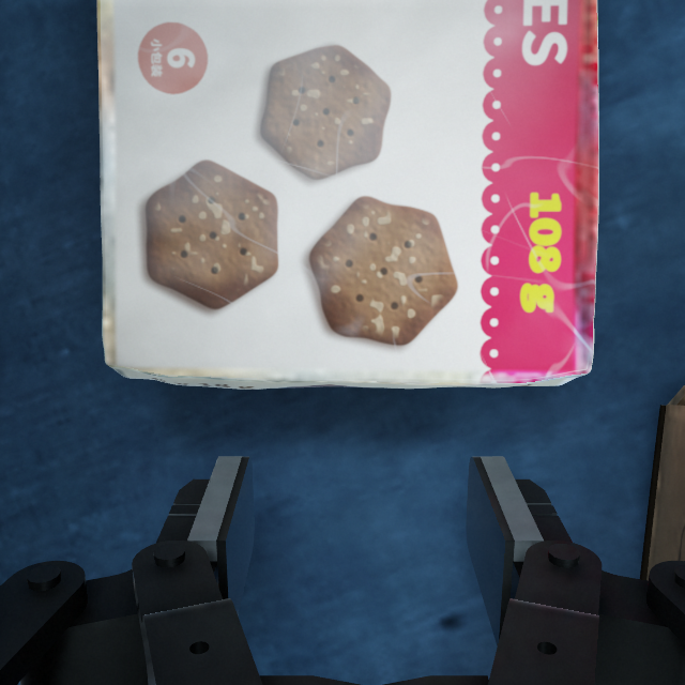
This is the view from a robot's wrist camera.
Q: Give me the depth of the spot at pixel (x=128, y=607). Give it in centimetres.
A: About 12.8 centimetres
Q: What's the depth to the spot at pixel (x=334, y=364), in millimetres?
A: About 165 millimetres
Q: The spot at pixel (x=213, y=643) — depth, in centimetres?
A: About 10.4 centimetres
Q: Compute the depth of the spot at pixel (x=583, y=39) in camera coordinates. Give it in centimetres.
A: About 16.2 centimetres
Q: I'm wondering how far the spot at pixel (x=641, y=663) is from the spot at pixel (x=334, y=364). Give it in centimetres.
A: About 7.7 centimetres
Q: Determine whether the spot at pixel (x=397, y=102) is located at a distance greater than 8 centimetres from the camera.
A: Yes
